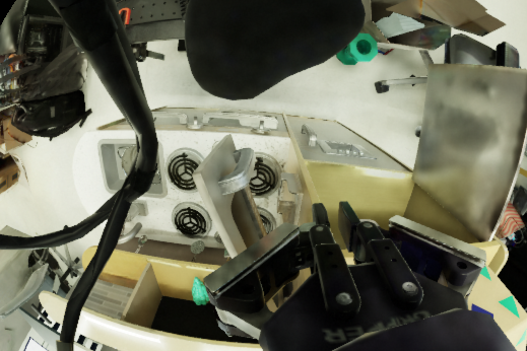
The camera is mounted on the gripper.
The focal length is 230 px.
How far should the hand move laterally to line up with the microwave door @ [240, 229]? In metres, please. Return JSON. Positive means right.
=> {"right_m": -0.094}
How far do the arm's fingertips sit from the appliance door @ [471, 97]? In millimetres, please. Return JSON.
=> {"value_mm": 305}
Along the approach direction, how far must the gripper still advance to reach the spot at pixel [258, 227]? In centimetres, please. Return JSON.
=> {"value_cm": 17.0}
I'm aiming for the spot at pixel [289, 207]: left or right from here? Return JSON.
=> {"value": "left"}
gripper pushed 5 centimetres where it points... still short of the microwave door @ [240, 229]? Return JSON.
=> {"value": true}
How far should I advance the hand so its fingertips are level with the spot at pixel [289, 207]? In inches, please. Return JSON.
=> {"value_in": 9.2}
